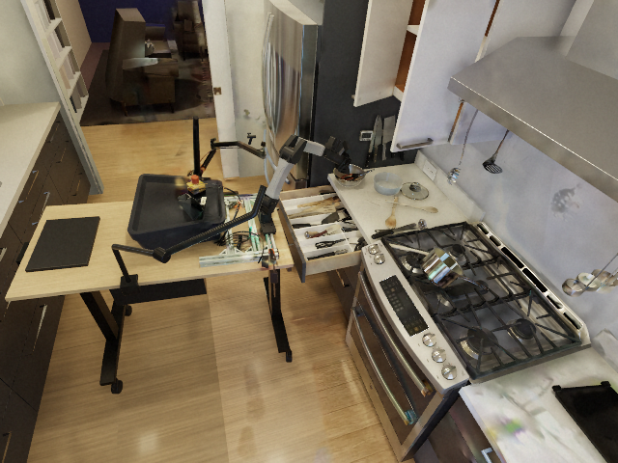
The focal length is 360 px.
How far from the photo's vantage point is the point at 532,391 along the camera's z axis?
51.66 inches

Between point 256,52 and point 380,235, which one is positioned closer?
point 380,235

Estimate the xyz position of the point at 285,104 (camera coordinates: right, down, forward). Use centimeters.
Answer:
(-14.2, -76.0, 214.9)

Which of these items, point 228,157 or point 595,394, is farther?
point 228,157

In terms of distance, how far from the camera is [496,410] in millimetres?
1253

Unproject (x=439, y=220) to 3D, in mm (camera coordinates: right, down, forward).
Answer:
(737, -63, 2022)

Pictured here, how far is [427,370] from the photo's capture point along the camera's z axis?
136.4cm

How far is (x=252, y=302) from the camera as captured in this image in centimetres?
263.4

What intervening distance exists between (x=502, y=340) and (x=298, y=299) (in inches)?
58.07

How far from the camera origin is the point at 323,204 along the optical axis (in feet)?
7.323

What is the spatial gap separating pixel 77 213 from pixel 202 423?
1320 millimetres

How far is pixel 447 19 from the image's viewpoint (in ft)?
4.077

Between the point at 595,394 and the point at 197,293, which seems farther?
the point at 197,293

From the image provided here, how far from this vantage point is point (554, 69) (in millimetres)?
1124

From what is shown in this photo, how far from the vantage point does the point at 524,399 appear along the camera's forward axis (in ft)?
4.221

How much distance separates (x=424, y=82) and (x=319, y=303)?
5.697ft

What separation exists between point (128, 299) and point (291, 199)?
42.88 inches
